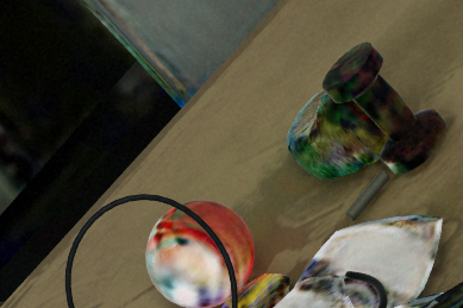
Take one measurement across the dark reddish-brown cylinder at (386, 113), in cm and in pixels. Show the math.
True span ≈ 8.5 cm
Endpoints: (336, 61), (429, 157)
Span in the image = sqrt((429 - 336)^2 + (157 - 61)^2) = 134 px
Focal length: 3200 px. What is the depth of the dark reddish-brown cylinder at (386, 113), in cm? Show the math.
Distance = focal length * true span / span in the image = 3200 * 8.5 / 134 = 203.0 cm
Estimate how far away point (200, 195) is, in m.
2.230
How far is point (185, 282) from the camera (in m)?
2.047
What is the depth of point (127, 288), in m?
2.202
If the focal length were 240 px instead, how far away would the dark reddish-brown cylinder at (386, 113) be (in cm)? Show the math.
Distance = focal length * true span / span in the image = 240 * 8.5 / 134 = 15.2 cm
